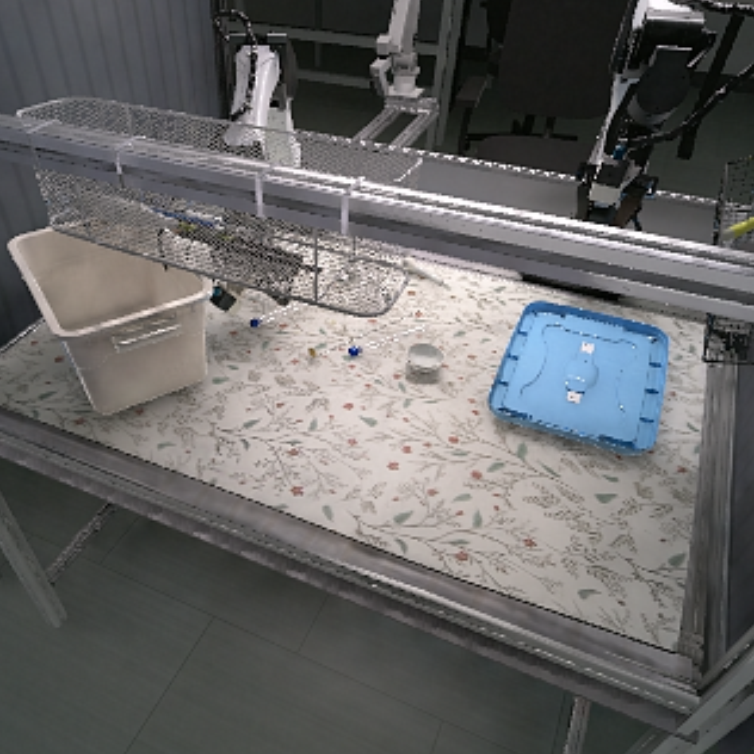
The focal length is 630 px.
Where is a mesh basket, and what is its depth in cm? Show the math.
Pixel: (194, 263)
Endpoints: (200, 274), (226, 121)
Size in pixels = √((226 - 200)² + (274 - 121)²) = 155 px
Physical size ≈ 15.1 cm
Distance from the camera = focal length × physical size / size in pixels = 630 × 15.1 / 155 = 61.4 cm
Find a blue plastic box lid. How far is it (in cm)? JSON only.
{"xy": [583, 385], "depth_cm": 101.6}
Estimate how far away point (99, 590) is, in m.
1.667
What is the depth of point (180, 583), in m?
1.678
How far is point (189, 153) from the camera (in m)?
0.525
